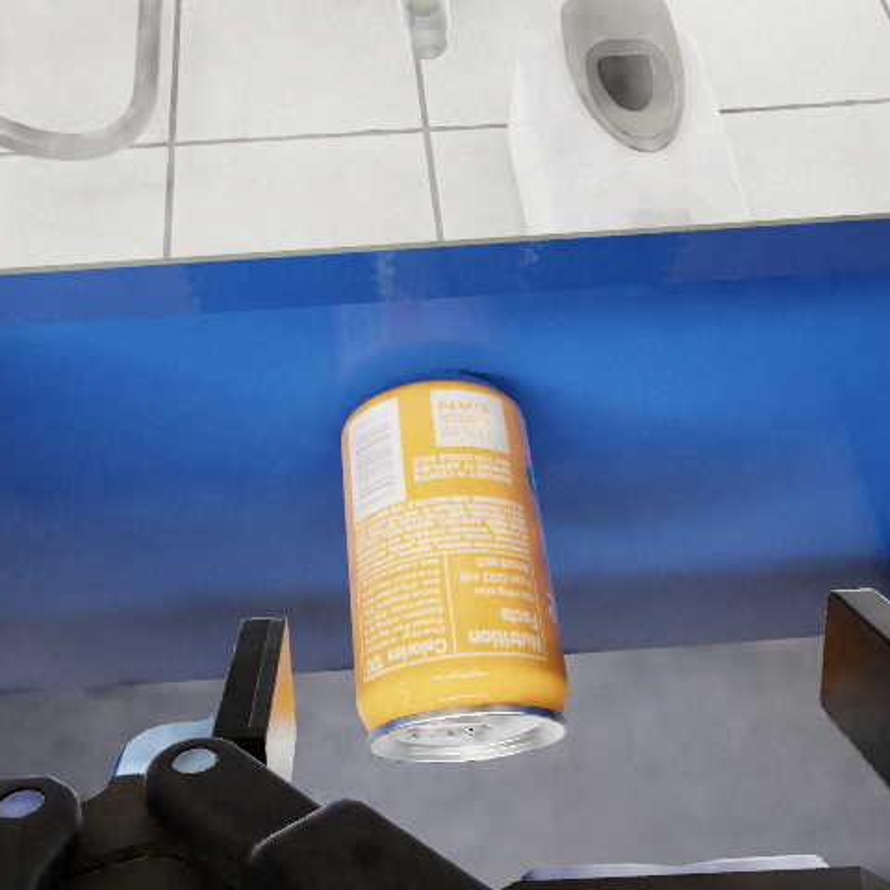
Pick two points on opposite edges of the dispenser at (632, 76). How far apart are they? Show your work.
Actual size ≈ 7.6 cm
Edges: (569, 76), (684, 76)
Size in pixels = 684 − 569 = 115 px
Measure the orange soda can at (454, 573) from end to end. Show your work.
Actual size ≈ 11.4 cm
Edges: (443, 373), (466, 761)
Size in pixels = √((466 − 443)² + (761 − 373)²) = 389 px
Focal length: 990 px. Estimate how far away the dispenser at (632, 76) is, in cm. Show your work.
Depth = focal length × actual size ÷ size in pixels = 990 × 7.6 ÷ 115 = 65.4 cm
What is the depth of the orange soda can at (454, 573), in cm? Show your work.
Depth = focal length × actual size ÷ size in pixels = 990 × 11.4 ÷ 389 = 29.0 cm
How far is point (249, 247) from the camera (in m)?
0.732
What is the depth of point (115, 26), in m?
0.856
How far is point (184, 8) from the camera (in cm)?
86.7
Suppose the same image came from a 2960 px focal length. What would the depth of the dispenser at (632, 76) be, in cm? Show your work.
Depth = focal length × actual size ÷ size in pixels = 2960 × 7.6 ÷ 115 = 195.6 cm
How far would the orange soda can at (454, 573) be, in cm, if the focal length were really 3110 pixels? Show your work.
Depth = focal length × actual size ÷ size in pixels = 3110 × 11.4 ÷ 389 = 91.1 cm
